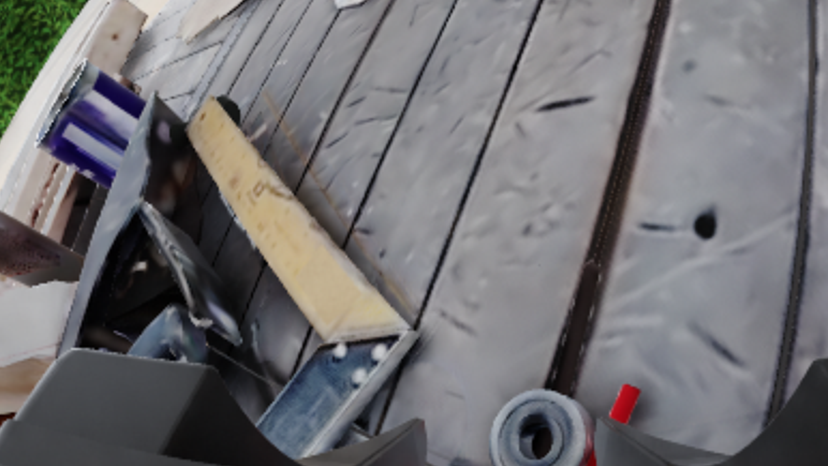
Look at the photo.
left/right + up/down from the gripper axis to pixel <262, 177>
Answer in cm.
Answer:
15.7 cm to the left and 3.6 cm down
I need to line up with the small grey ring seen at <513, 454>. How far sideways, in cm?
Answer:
0.2 cm to the right
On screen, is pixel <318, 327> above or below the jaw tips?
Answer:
above
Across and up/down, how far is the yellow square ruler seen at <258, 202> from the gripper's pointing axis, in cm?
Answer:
15.6 cm to the left and 4.7 cm down
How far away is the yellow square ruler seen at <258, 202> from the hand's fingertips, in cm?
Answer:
26.1 cm
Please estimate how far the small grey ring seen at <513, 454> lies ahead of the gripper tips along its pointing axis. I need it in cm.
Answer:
2.7 cm
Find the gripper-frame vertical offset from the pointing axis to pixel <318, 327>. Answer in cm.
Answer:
7.1 cm down
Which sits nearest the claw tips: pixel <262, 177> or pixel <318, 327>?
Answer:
pixel <318, 327>
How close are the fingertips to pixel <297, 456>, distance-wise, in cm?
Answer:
15.1 cm
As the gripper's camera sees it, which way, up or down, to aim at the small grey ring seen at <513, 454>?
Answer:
down
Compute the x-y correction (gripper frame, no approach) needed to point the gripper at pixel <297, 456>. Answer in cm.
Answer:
9.8 cm to the left and 10.0 cm down
